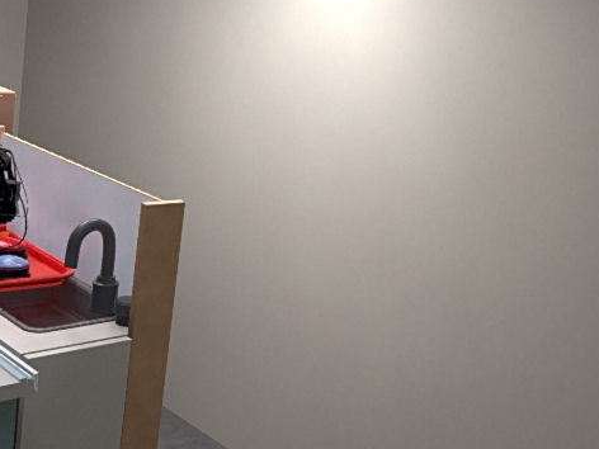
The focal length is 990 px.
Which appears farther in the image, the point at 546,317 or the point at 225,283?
the point at 225,283

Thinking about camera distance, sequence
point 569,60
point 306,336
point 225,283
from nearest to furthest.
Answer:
point 569,60 < point 306,336 < point 225,283

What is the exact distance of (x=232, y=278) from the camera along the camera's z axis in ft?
9.449

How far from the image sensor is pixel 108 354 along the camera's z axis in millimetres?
1691

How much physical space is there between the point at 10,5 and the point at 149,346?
2215 mm

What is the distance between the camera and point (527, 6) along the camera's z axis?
2094mm

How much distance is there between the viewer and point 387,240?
243.6 centimetres

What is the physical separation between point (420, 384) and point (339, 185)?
542mm

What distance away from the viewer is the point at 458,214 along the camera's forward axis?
2.271 metres

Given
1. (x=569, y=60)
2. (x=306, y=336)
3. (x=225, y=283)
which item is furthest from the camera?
(x=225, y=283)

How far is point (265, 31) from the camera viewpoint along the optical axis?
2700 mm

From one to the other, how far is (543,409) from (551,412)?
0.020m

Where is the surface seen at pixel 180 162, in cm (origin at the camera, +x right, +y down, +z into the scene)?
(-35.9, -18.7, 301.9)

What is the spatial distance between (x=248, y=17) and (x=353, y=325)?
2.972 ft

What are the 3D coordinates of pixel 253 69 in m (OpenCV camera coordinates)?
(-0.129, -0.433, 2.749)

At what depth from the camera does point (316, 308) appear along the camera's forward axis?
8.651ft

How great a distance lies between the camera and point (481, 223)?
2.227 metres

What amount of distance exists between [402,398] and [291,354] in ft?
1.319

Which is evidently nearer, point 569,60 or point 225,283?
point 569,60

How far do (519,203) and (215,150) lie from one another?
3.469 feet

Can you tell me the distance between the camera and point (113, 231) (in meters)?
1.783

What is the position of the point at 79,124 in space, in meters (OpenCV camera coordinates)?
(-0.753, -0.342, 3.417)

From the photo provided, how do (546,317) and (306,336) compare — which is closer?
(546,317)
